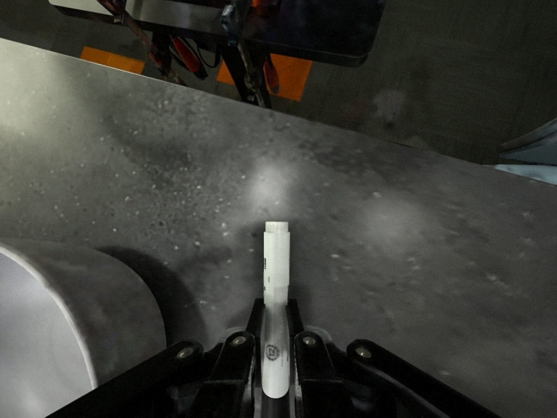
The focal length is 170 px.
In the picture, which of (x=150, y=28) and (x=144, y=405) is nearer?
(x=144, y=405)

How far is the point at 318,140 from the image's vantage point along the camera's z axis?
131 millimetres

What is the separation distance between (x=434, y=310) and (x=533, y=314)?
0.190 ft

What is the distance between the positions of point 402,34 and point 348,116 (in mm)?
627

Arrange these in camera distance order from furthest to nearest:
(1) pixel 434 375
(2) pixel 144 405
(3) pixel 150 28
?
(3) pixel 150 28, (1) pixel 434 375, (2) pixel 144 405

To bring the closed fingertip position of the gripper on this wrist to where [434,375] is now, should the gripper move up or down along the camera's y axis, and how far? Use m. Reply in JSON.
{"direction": "down", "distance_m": 0.044}

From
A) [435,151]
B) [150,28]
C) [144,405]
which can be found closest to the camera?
[144,405]

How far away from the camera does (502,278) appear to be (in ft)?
0.370

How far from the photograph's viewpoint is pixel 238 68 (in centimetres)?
44.0

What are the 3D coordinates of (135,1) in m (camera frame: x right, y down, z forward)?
(-0.250, -0.363, 0.298)

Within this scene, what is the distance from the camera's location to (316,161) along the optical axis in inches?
5.14

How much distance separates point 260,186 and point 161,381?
0.363ft

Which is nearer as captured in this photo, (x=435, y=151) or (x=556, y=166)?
(x=556, y=166)

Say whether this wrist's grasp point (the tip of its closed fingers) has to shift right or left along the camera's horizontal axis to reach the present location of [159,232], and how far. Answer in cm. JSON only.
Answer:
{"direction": "left", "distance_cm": 9.8}

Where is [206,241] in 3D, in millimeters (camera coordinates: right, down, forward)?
(-57, 26, 137)

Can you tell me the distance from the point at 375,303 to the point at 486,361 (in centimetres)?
7.5

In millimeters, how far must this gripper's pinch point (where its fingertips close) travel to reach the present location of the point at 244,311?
34

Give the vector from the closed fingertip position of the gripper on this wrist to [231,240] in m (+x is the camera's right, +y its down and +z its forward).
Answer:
(-0.035, -0.043, 0.025)

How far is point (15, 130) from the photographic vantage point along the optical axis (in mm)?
164

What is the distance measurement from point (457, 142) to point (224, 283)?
4.907 feet

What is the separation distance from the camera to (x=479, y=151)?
1.003 metres

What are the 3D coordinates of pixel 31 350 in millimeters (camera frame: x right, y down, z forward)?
(-197, 113, 136)

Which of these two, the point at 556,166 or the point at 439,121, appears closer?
the point at 556,166

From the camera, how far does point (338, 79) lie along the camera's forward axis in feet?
3.677

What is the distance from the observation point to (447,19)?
1.066m

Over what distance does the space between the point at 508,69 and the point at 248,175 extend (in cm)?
182.6

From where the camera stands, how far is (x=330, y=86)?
3.685ft
